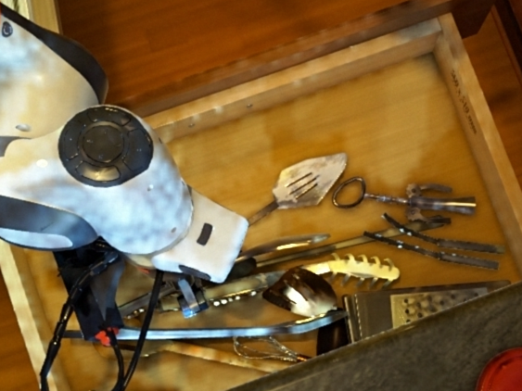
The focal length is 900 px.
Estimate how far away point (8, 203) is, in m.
0.713
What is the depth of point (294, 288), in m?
1.084
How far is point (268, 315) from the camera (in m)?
1.080
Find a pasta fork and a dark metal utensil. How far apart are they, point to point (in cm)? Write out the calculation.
Pasta fork: at (393, 272), depth ~ 105.5 cm
Dark metal utensil: at (453, 258), depth ~ 108.1 cm
Offset in the image plane ~ 7.8 cm
Depth offset = 108.1 - 105.5 = 2.6 cm
Straight-line distance = sqrt(offset in the image plane**2 + depth offset**2) = sqrt(7.8**2 + 2.6**2) = 8.2 cm
